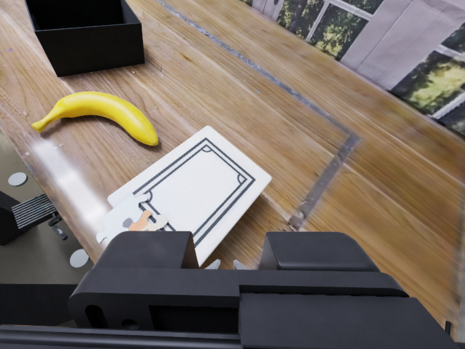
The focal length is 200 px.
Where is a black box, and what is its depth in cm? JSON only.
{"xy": [65, 20], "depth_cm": 38.8}
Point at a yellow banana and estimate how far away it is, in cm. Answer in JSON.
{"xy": [132, 124], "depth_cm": 29.8}
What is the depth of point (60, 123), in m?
0.31
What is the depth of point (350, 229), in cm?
30.8
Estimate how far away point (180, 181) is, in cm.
23.3
